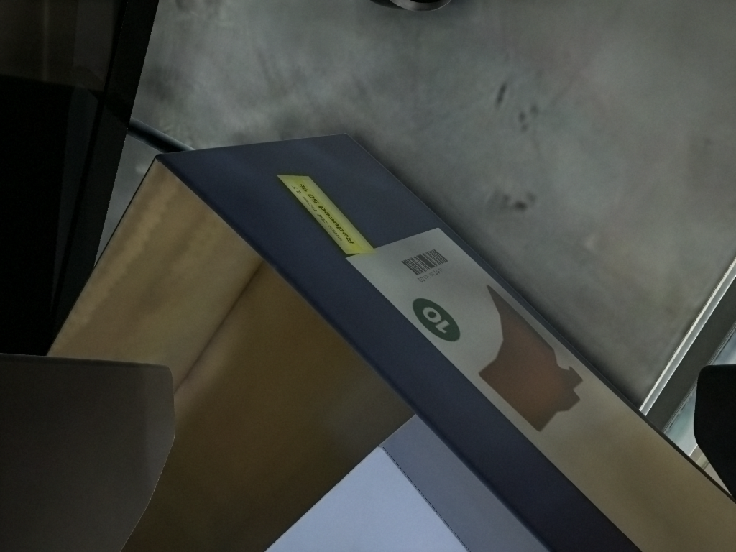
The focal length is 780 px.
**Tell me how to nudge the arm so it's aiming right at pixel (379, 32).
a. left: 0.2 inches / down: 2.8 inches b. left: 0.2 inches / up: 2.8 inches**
b

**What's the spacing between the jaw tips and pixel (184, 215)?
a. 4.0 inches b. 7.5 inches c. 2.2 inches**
b

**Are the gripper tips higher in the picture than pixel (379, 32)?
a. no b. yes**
a

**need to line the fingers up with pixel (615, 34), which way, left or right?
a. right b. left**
a

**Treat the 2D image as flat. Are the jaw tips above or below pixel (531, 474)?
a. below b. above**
b

